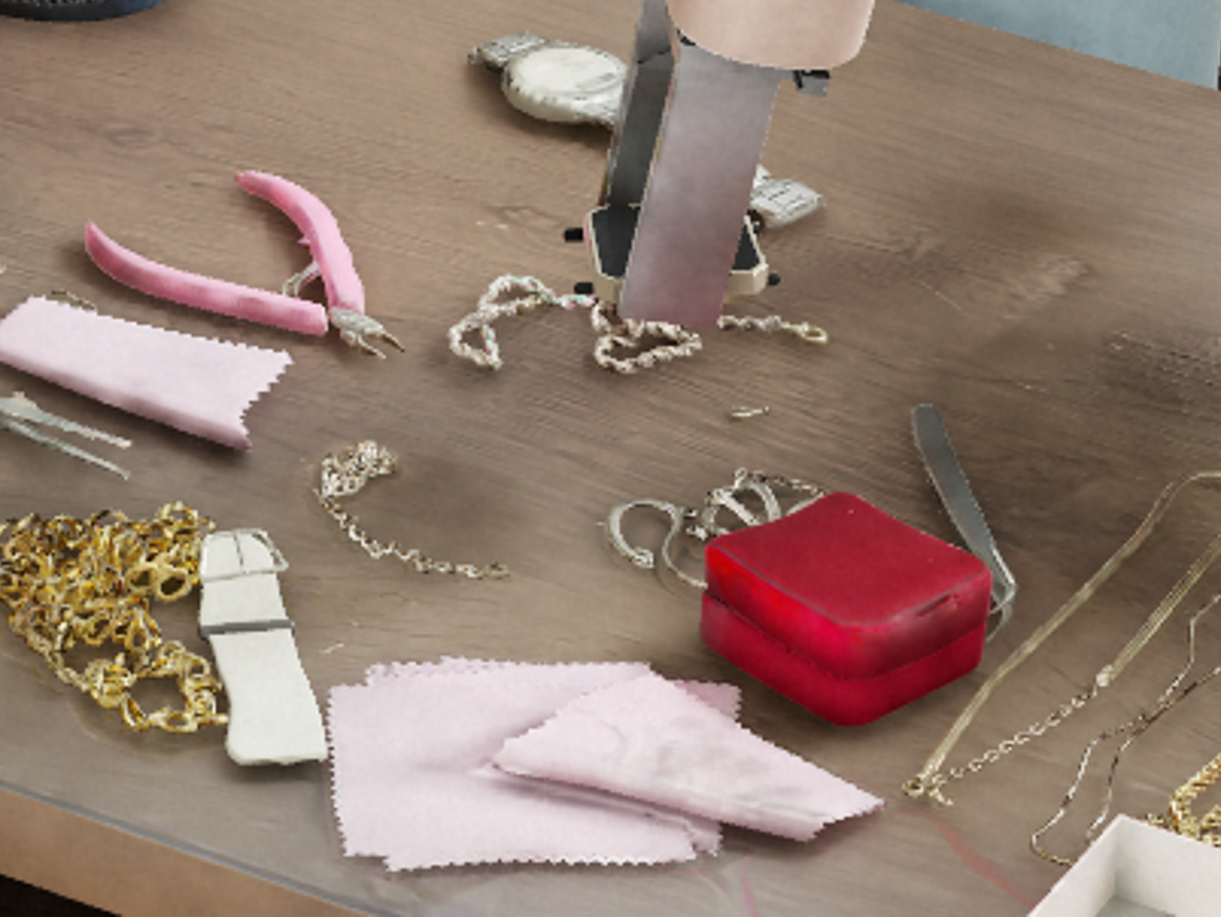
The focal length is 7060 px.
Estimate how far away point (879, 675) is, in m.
1.754
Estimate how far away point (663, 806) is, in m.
1.724
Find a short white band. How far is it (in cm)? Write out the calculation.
Pixel: (241, 648)
Edges: (213, 658), (294, 640)
Size in the image = √((294 − 213)² + (658 − 640)²) = 83 px
True size ≈ 2.2 cm
Depth = focal length × true size ÷ size in the image = 7060 × 2.2 ÷ 83 = 187.1 cm
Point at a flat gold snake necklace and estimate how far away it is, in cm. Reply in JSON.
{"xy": [979, 696], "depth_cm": 177.6}
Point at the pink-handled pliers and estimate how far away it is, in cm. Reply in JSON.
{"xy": [335, 256], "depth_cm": 194.8}
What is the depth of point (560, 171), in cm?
201.5
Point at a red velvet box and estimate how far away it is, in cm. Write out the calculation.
Pixel: (833, 608)
Edges: (710, 540), (968, 672)
Size in the image = √((968 − 710)² + (672 − 540)²) = 290 px
True size ≈ 7.3 cm
Depth = focal length × true size ÷ size in the image = 7060 × 7.3 ÷ 290 = 177.7 cm
